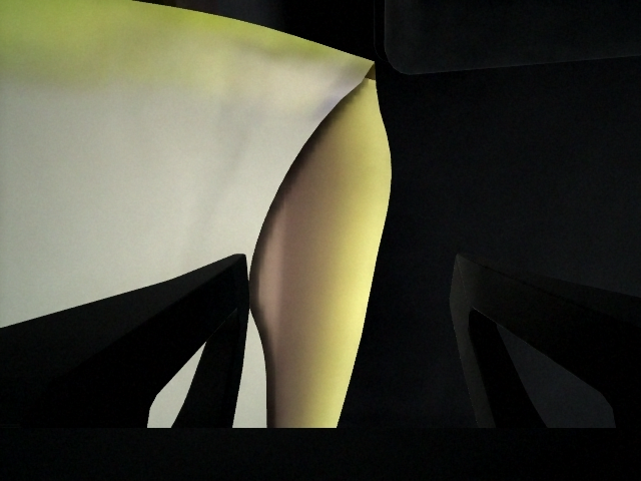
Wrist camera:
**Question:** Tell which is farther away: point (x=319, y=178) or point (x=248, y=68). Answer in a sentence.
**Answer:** Between point (x=319, y=178) and point (x=248, y=68), the more distant from the lens is point (x=319, y=178).

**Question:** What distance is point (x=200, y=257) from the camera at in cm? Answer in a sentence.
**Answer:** From the lens, point (x=200, y=257) is about 15.9 centimetres away.

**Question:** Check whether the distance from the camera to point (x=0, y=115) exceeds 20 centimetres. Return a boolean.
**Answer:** false

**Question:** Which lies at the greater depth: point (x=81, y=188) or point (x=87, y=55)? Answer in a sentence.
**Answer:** Given point (x=81, y=188) and point (x=87, y=55), the farther one from the lens is point (x=81, y=188).

